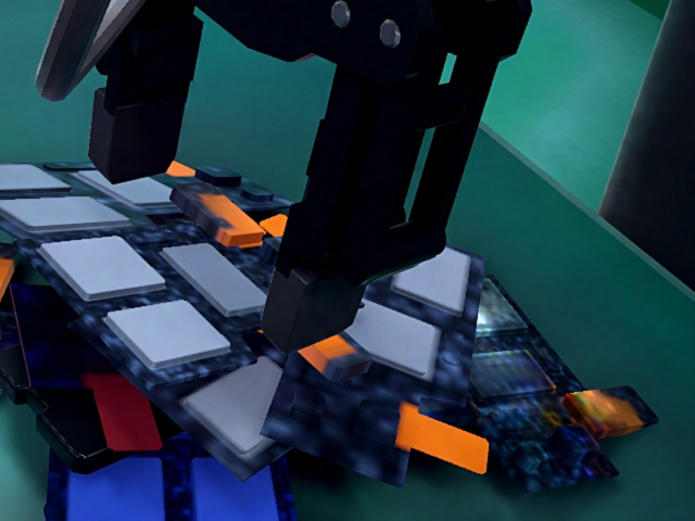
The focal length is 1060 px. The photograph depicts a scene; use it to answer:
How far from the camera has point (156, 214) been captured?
0.838ft

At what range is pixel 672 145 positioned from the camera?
388 millimetres

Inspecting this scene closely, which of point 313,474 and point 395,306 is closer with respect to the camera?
point 313,474

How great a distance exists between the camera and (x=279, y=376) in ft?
0.751

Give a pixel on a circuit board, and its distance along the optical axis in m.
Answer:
(146,283), 0.216 m

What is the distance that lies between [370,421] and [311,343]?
2.7 cm

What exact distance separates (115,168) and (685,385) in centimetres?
15.2

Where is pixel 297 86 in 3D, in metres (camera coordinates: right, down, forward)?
(-0.017, -0.059, 0.356)

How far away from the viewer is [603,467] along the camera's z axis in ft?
0.793

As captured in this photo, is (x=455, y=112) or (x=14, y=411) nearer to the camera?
(x=455, y=112)

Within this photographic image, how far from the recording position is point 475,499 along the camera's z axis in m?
0.236

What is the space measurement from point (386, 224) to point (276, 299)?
33 millimetres

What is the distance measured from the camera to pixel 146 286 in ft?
0.706

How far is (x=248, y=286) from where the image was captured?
9.10 inches

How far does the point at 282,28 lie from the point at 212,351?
0.223ft

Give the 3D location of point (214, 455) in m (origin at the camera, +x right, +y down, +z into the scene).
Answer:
(-0.026, 0.038, 0.205)

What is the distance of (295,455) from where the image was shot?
0.786 ft

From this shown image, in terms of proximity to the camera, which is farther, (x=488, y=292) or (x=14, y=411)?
(x=488, y=292)
